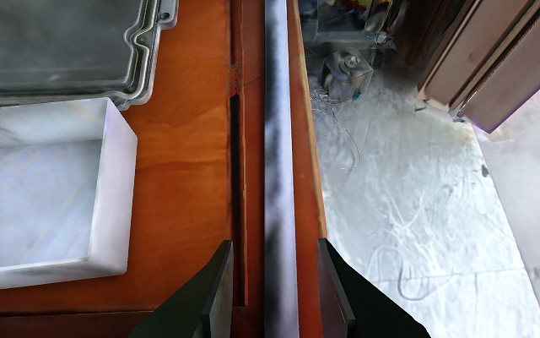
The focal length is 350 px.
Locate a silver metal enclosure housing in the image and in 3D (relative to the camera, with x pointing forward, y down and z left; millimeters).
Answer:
(165, 16), at (288, -126, 86)

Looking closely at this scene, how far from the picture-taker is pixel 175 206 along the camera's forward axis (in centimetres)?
24.5

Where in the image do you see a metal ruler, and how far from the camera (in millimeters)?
(285, 258), 218 millimeters

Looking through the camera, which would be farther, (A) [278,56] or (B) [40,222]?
(A) [278,56]

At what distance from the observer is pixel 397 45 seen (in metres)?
0.798

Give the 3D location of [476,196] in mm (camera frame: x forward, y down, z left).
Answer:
(689, 54, -410)

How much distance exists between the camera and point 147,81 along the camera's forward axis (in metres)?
0.256

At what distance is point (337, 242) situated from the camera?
0.656 meters

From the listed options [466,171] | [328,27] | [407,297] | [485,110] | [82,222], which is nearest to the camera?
[82,222]

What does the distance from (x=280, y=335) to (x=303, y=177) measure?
0.102m

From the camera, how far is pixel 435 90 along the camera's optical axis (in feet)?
2.329

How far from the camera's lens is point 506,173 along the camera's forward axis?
709mm

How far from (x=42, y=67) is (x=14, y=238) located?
124 mm

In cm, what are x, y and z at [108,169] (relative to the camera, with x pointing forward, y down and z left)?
(21.3, 0.0, 9.9)

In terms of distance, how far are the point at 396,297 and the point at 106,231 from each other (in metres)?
0.554

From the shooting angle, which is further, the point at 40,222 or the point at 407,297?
the point at 407,297

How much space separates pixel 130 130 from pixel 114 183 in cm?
5.2

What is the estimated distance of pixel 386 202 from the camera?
0.687 metres

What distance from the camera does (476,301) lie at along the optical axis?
0.609 metres
